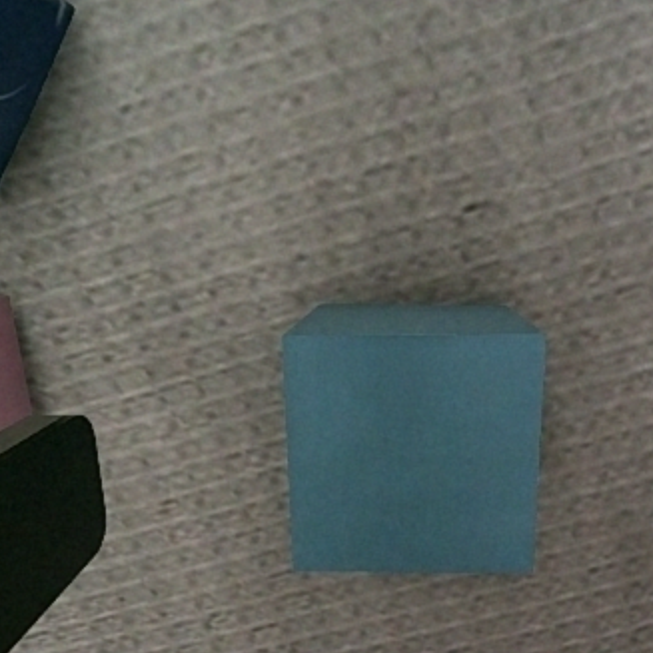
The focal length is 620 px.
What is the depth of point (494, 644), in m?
0.191
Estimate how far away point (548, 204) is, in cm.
15.9
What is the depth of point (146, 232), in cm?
16.3
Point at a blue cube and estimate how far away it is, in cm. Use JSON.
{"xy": [414, 458], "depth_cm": 12.4}
